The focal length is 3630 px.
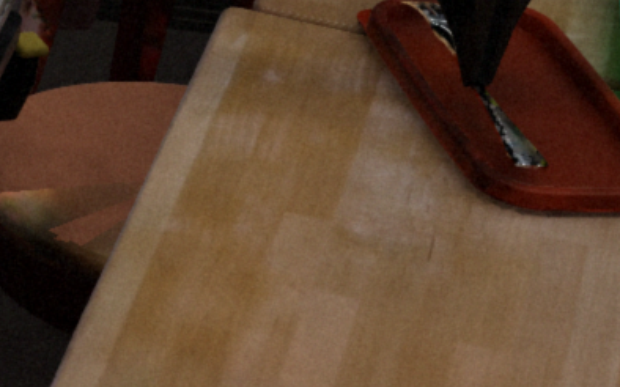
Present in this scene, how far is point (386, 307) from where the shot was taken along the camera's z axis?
1781 mm

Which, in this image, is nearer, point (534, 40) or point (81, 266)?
point (534, 40)

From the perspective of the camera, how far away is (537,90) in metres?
2.04

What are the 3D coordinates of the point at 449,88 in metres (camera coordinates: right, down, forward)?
(0.077, -0.058, 2.017)

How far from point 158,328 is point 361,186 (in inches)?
8.22

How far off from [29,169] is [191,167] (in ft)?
2.19

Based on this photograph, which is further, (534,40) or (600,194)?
(534,40)

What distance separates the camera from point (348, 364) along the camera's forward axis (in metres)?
1.72

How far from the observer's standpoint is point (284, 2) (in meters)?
2.09

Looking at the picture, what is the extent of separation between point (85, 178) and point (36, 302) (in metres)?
0.10

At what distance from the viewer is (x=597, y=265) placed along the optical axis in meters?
1.86

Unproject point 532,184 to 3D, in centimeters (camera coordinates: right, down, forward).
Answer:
(11.7, -0.5, 190.2)

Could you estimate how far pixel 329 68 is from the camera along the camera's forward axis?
2.02 m

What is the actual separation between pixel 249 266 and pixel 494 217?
15.9 cm

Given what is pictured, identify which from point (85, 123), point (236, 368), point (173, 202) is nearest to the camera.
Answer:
point (236, 368)

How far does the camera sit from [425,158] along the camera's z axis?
1938mm

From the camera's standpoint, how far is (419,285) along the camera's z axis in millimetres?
1807
